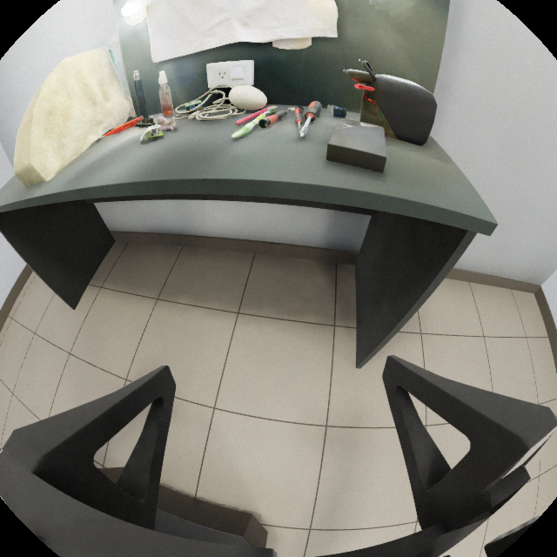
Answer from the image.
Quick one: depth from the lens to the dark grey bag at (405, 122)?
345 millimetres

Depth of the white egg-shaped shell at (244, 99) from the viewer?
427 millimetres

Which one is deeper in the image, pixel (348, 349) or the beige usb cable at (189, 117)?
pixel (348, 349)

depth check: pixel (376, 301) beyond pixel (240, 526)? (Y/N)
Y

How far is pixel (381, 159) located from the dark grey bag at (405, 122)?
184 millimetres

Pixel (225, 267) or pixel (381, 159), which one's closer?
pixel (381, 159)

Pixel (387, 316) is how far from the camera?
616 millimetres

